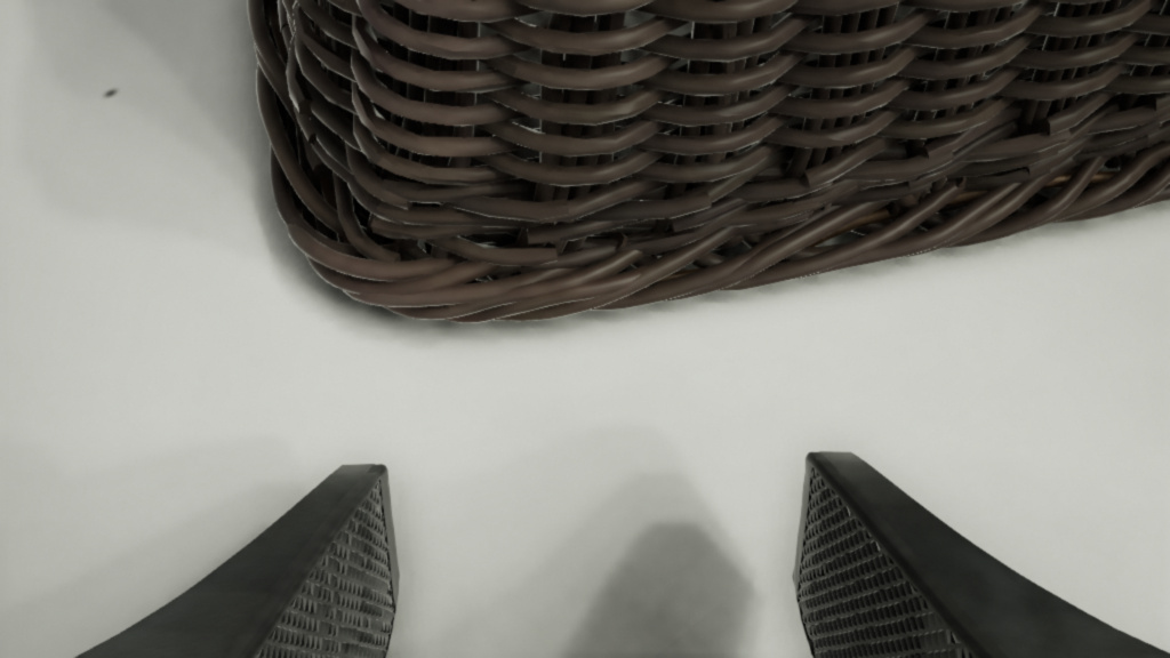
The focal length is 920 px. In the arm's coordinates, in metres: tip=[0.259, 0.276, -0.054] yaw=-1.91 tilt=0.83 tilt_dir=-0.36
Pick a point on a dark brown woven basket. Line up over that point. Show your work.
Dark brown woven basket: at (399, 223)
Where the gripper would land: (592, 535)
Gap right in the image ≈ -0.030 m
Gap up in the image ≈ 0.045 m
Image right, in the arm's axes = (cos(yaw), sin(yaw)) = (cos(-1.91), sin(-1.91)) = (-0.333, -0.943)
Image up, in the arm's axes = (-sin(yaw), cos(yaw)) = (0.943, -0.333)
Move = gap right × image right + gap up × image up = -0.030 × (-0.333, -0.943) + 0.045 × (0.943, -0.333) = (0.052, 0.013) m
New position = tip + move = (0.259, 0.276) + (0.052, 0.013) = (0.311, 0.289) m
Length of the move = √(0.052² + 0.013²) = 0.054 m
Lined up to begin with (within 0.02 m)? 0.054 ≥ 0.02, so no
